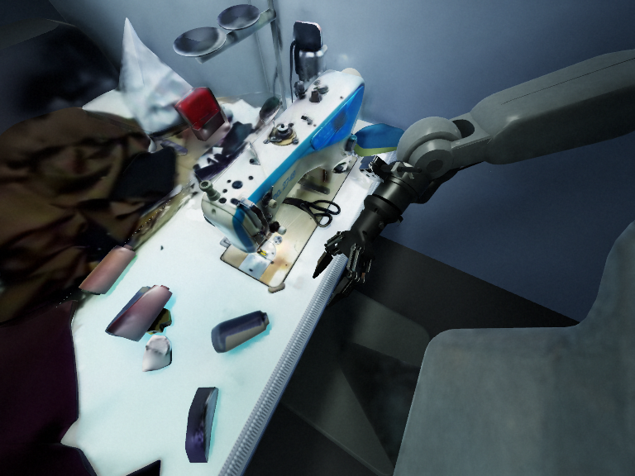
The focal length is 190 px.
Can you tell how far the tapered cylinder seen at (x=245, y=331) is from the camera? A rough figure will do.
Around 39 cm
What's the camera's distance to the dark grey disc seen at (x=199, y=40)? A rough figure will do.
Around 41 cm
Quick one: depth of the red box seen at (x=197, y=109)? A rough figure will do.
Around 68 cm
does the dark purple block seen at (x=199, y=450) sit further than 10 cm away from the lens
Yes
